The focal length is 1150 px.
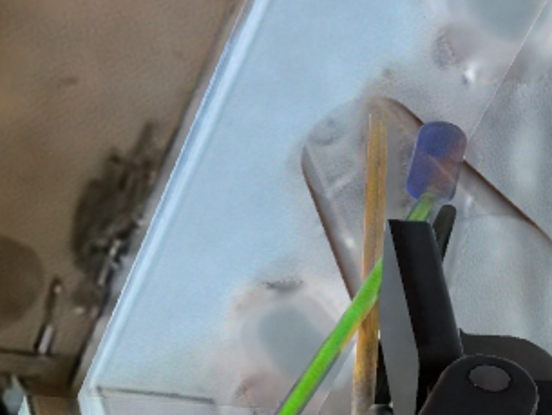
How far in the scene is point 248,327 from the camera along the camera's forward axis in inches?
19.21

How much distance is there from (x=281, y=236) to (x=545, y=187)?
10.7 cm

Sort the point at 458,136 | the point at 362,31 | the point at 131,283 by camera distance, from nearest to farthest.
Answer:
the point at 458,136, the point at 362,31, the point at 131,283

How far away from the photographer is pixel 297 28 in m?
0.41

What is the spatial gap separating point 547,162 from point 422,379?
0.938 ft

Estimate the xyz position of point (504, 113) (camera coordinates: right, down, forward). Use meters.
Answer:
(0.088, -0.037, 0.447)

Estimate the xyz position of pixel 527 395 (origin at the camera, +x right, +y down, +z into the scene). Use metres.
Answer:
(0.030, 0.022, 0.139)

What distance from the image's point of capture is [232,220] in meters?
0.45

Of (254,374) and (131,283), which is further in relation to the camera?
(254,374)

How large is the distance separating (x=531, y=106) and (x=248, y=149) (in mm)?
107

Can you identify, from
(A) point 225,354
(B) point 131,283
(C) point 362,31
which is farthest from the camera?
(A) point 225,354

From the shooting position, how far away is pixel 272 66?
416 millimetres

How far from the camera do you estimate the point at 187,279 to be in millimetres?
463

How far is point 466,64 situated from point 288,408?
0.600 ft

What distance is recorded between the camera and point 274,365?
50.6 cm

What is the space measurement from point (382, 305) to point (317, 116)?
25.5 cm

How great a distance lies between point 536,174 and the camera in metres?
0.42

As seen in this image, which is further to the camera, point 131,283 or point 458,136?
point 131,283

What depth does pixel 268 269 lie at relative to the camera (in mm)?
472

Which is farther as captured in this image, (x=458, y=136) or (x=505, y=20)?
(x=505, y=20)

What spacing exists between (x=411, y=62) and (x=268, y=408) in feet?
0.58

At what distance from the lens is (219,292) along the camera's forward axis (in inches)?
18.58

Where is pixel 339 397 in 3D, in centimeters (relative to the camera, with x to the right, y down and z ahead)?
(2.8, 8.5, 51.8)
